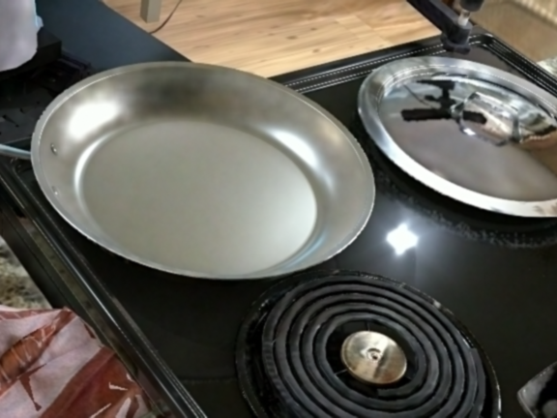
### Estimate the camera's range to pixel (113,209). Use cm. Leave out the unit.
75.2

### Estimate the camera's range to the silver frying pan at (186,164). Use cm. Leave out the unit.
82.0

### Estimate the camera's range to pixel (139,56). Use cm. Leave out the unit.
122.4

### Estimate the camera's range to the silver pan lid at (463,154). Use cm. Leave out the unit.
92.7

